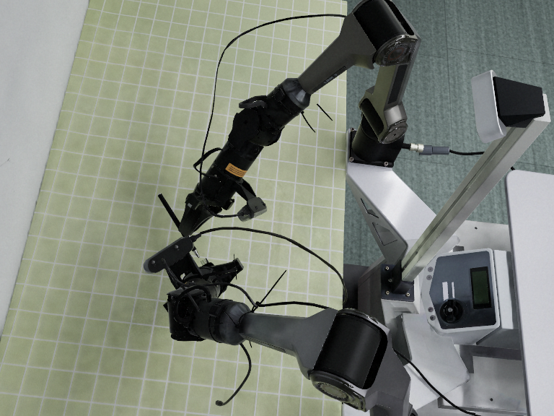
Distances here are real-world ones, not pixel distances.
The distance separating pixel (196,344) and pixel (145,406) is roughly thirteen centimetres.
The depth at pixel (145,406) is one hundred six centimetres.
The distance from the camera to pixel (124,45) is one hundred forty centimetres.
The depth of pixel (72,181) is one hundred twenty-four centimetres.
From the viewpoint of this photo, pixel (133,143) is one hundred twenty-nine centimetres away.
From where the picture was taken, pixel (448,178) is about two hundred twenty-six centimetres away.
